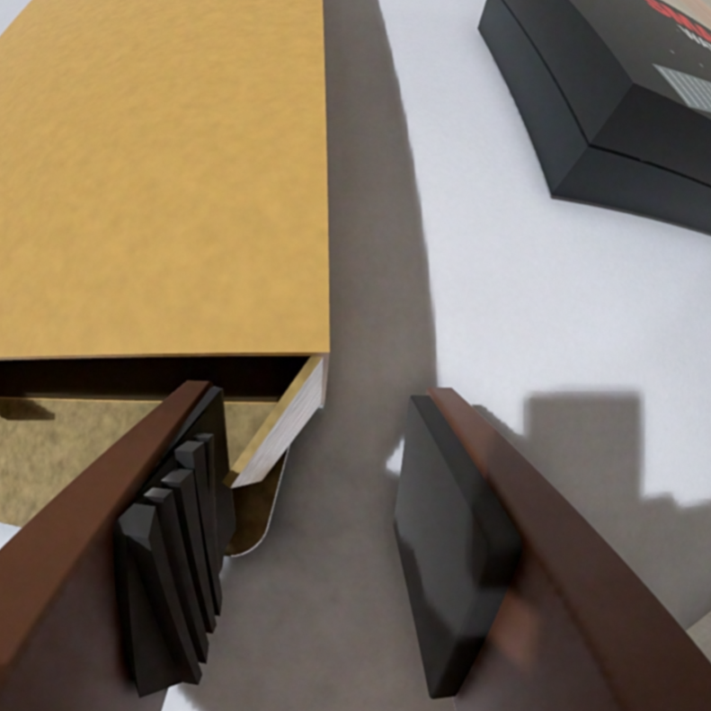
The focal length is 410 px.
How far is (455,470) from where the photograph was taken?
40 millimetres

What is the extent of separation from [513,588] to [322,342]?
3.2cm

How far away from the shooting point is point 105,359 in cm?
8.1

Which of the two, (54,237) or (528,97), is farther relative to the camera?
(528,97)

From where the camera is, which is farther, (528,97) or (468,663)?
(528,97)

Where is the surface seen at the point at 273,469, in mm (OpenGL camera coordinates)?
(-15, -22, -76)

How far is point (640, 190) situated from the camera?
3.82 inches

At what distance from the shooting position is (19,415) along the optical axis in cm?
7.5

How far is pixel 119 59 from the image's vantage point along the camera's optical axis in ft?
0.20

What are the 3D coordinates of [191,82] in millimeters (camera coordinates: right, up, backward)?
(-27, 48, -57)

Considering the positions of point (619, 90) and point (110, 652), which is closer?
point (110, 652)

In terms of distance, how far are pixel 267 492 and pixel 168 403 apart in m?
0.03

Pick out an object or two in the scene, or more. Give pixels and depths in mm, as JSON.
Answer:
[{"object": "black smartwatch box", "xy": [644, 100], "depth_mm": 65}]

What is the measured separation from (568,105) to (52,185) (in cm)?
12.0

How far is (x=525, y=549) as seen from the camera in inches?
1.13

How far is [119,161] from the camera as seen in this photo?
5.2 cm

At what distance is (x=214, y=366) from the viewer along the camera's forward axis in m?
0.08

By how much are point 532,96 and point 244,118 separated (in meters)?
0.10
